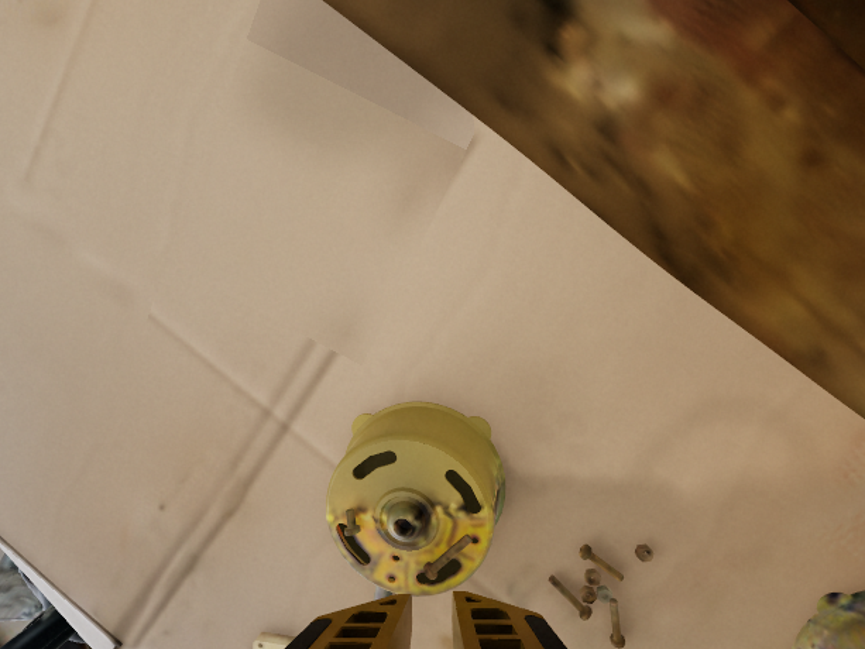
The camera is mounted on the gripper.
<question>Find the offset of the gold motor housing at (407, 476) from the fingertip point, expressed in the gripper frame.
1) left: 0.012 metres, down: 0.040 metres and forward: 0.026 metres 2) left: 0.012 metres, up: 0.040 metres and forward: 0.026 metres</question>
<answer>2</answer>
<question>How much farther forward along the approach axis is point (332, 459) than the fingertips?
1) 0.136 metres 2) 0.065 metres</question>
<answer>2</answer>
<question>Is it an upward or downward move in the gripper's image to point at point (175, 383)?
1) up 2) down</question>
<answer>1</answer>
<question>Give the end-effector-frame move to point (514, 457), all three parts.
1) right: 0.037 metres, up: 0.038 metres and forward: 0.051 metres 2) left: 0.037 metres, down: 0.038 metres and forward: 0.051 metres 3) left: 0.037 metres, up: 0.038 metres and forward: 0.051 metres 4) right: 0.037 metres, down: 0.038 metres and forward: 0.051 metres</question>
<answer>1</answer>
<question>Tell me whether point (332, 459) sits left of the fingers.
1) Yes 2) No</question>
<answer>1</answer>
